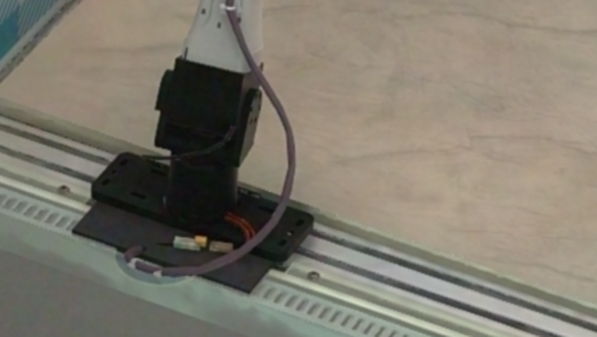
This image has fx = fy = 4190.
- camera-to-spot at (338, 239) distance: 12.5 feet
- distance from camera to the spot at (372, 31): 13.3 feet
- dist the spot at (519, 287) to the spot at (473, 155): 0.6 feet
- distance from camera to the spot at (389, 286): 12.3 feet
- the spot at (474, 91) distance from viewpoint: 13.1 feet
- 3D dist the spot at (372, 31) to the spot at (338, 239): 1.1 feet
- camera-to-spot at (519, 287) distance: 12.4 feet
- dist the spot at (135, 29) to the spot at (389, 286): 1.5 feet
